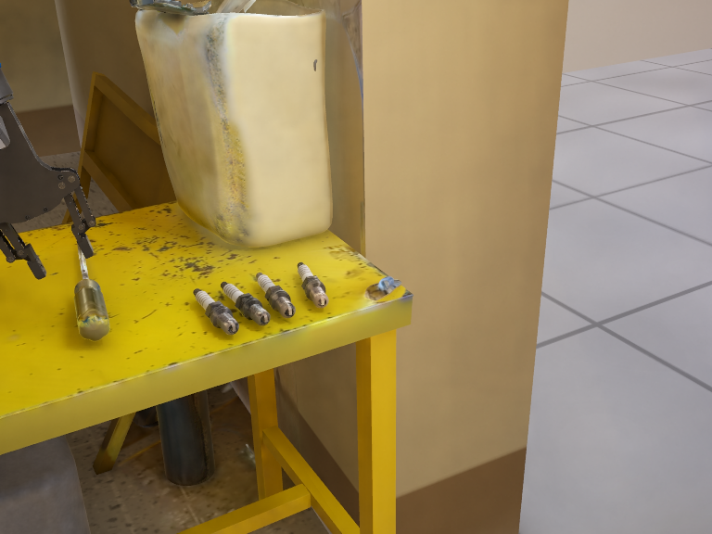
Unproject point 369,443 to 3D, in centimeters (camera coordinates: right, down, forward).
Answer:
(1.5, 19.1, 85.0)

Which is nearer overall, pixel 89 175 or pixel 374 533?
pixel 374 533

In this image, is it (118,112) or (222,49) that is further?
(118,112)

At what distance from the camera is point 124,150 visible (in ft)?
5.28

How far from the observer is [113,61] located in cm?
209.0

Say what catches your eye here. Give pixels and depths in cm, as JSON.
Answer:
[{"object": "dark grey cylinder", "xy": [187, 454], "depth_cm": 133.5}, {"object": "cream plastic container", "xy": [233, 145], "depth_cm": 81.7}, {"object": "spark plug", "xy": [284, 307], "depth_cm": 72.7}, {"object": "screwdriver", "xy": [89, 328], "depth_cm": 68.7}]

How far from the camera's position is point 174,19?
0.80m

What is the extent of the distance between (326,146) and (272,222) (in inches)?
4.09

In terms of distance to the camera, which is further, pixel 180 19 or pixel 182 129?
pixel 182 129

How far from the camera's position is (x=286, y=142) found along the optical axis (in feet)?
2.78

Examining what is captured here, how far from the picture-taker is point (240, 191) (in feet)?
2.75

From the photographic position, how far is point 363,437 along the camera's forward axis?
2.818 feet

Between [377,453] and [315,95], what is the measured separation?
39.2 cm

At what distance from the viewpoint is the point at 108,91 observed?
1.65 m

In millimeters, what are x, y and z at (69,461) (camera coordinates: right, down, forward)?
(-381, 259, 1048)

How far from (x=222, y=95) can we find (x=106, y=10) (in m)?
1.42

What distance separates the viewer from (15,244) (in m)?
0.69

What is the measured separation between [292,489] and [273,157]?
1.578 feet
